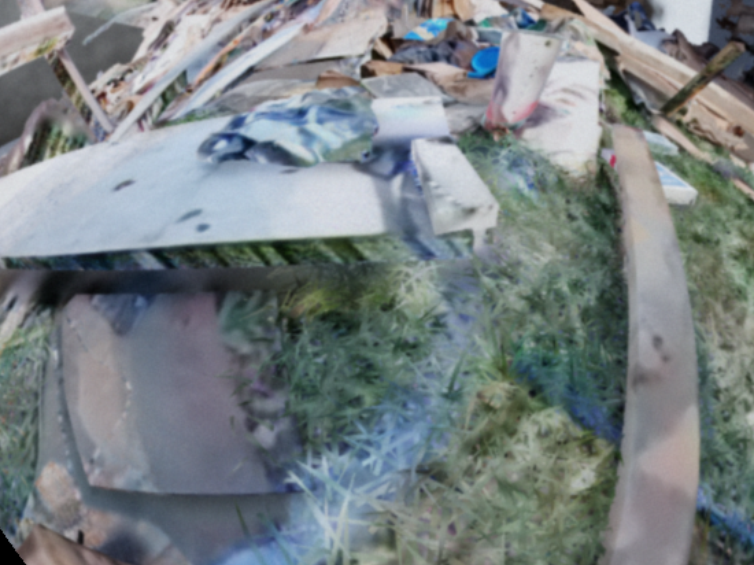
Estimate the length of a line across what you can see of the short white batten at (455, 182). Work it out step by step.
Actual span: about 2.7 cm
Endpoints: (423, 191), (478, 176)
Apparent span = sqrt((478 - 423)^2 + (191 - 176)^2) = 57 px
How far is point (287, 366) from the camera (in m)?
0.141
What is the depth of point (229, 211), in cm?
15.8
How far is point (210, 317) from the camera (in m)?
0.157
